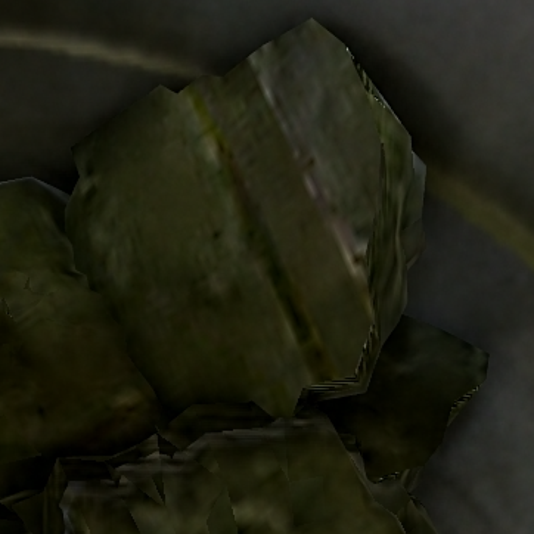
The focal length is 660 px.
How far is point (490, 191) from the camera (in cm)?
9.2
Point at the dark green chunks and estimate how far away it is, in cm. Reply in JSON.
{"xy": [189, 191], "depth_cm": 9.2}
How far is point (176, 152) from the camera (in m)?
0.094
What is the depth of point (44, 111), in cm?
10.2
